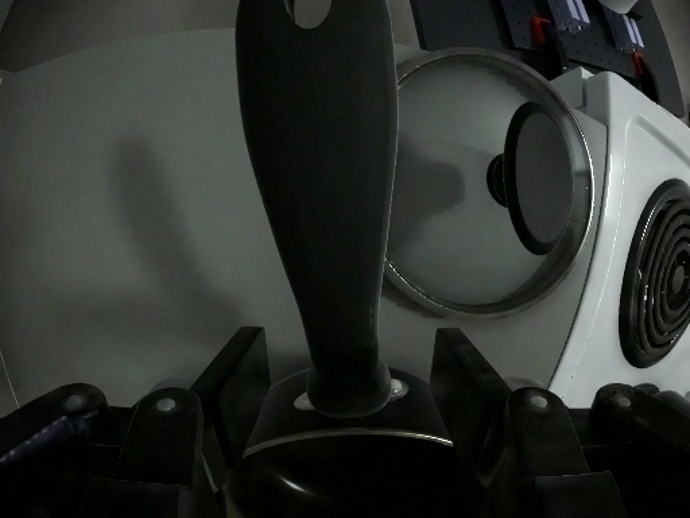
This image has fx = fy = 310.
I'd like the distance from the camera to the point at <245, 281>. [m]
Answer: ~0.166 m
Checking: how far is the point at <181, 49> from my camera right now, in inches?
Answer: ~5.5 in
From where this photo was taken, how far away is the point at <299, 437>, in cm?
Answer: ~10.2 cm
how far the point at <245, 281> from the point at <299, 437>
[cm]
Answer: ~9.3 cm
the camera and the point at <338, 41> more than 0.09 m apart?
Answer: no
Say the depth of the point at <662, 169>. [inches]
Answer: ~6.1 in
